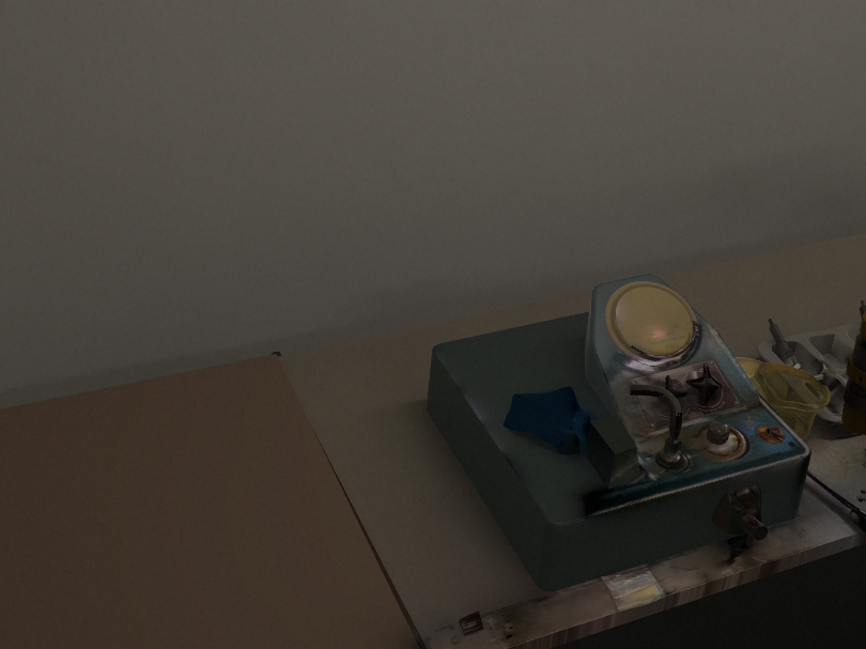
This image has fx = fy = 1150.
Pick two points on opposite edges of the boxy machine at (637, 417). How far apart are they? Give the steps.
Actual size ≈ 44.9 cm
Edges: (489, 511), (734, 357)
Size in the image = √((734 - 489)² + (511 - 357)²) = 289 px
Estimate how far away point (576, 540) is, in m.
1.54
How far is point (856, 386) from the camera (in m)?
1.42
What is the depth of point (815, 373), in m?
1.99
